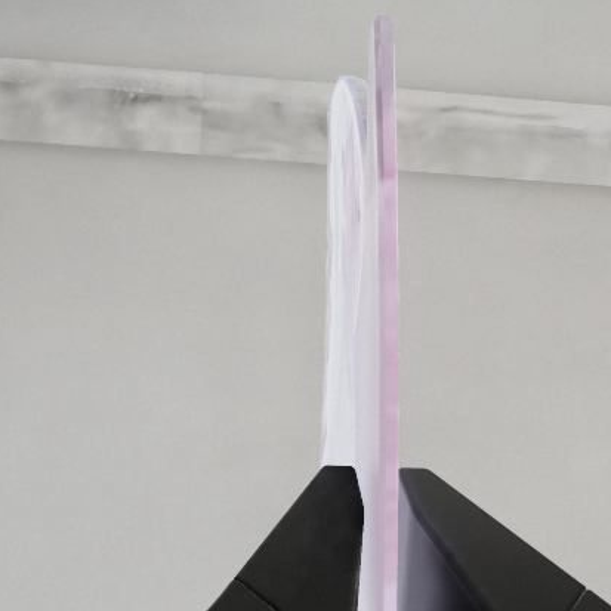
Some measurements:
Report the depth value at the spot at (596,170). Answer in centimetres. Tell me briefly.
Looks like 32.8 centimeters.
Using depth, how far is the spot at (90,330) from the long pale grey strip @ (481,133)? Answer in centimetres. Tell me briefly.
Around 15.8 centimeters, point to point.
Estimate the distance from the camera to the long pale grey strip @ (481,133). Answer in centimetres. Tell me briefly.
32.4 centimeters.
Camera distance of the spot at (90,330)? Answer in centimetres. Answer in a sentence.
I'd estimate 30.6 centimeters.
I need to know which is nearer the camera, the spot at (567,377) or the spot at (376,19). Answer in a sentence.
The spot at (376,19) is closer to the camera.
Find the distance between the spot at (56,527) and the camera. Answer in centimetres. Answer in a sentence.
It's roughly 29.5 centimeters from the lens.
Check whether the distance from the camera to the spot at (440,99) exceeds 10 centimeters. (Y/N)
Y
Estimate how far from the lens the spot at (601,141) is. Answer in centimetres. Tell me briefly.
Maybe 32.7 centimeters.
